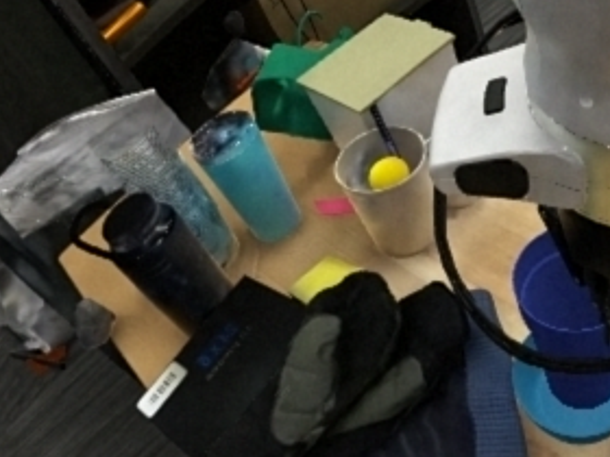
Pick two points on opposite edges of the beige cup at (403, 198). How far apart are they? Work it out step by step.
Physical size ≈ 14.2 cm
Edge pixels: (363, 133), (431, 243)
Size in pixels = √((431 − 363)² + (243 − 133)²) = 129 px
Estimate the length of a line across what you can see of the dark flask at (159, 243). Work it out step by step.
Physical size ≈ 8.7 cm
Edge pixels: (129, 280), (181, 218)
Size in pixels = √((181 − 129)² + (280 − 218)²) = 81 px
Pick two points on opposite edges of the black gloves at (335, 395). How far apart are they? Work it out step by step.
Physical size ≈ 11.6 cm
Edge pixels: (285, 353), (385, 438)
Size in pixels = √((385 − 285)² + (438 − 353)²) = 131 px
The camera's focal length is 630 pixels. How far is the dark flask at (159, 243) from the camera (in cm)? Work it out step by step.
Depth = focal length × physical size ÷ size in pixels = 630 × 8.7 ÷ 81 = 67.7 cm
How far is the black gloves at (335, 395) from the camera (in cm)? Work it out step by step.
Depth = focal length × physical size ÷ size in pixels = 630 × 11.6 ÷ 131 = 55.8 cm
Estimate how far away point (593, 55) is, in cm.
16.0
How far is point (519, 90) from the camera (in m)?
0.229
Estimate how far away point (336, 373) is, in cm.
53.3
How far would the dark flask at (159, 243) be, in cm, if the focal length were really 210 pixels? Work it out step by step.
Depth = focal length × physical size ÷ size in pixels = 210 × 8.7 ÷ 81 = 22.6 cm
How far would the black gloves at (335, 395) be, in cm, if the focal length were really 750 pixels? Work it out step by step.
Depth = focal length × physical size ÷ size in pixels = 750 × 11.6 ÷ 131 = 66.4 cm
